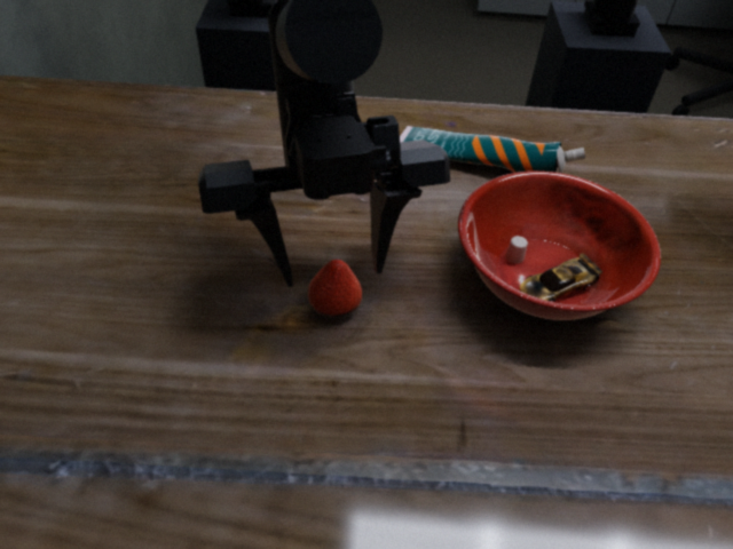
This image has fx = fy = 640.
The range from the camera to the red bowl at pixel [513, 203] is 58.8 cm.
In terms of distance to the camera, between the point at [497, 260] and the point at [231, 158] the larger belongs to the point at [231, 158].
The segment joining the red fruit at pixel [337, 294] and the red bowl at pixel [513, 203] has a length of 19.4 cm.
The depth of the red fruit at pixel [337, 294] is 50.9 cm.
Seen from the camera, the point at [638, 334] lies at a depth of 53.2 cm.
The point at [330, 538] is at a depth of 41.1 cm.
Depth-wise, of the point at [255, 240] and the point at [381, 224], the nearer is the point at [381, 224].
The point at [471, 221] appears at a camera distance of 55.1 cm.
